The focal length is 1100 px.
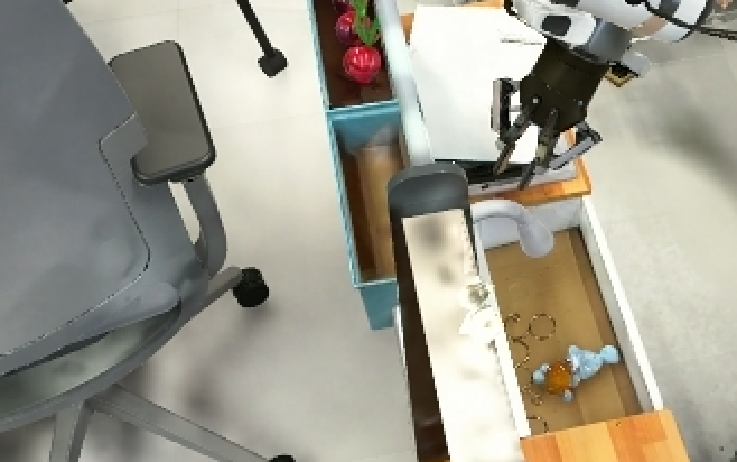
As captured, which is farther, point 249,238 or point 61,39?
point 249,238

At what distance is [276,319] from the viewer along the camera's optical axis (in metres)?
2.062

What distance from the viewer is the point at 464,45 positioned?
5.131 feet

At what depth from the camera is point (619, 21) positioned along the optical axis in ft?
3.407

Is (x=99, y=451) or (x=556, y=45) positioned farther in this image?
(x=99, y=451)

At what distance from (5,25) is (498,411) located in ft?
2.330

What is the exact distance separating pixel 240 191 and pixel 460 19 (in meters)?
0.798

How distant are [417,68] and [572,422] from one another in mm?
537

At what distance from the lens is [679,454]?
121.6 cm

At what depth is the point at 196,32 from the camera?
254.8 cm

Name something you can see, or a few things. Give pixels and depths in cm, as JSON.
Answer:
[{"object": "radish", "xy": [355, 66], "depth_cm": 139.3}, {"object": "grey faucet", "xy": [540, 236], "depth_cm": 121.7}]

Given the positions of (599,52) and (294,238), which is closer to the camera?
(599,52)

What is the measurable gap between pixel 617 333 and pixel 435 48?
1.589 feet

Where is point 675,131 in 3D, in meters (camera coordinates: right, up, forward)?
(0.633, 0.205, 2.224)

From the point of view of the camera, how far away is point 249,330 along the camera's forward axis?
6.739 ft

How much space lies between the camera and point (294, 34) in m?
2.510

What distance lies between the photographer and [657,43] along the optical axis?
2374 mm

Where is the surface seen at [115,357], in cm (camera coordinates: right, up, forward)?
(-36.4, -18.1, 161.7)
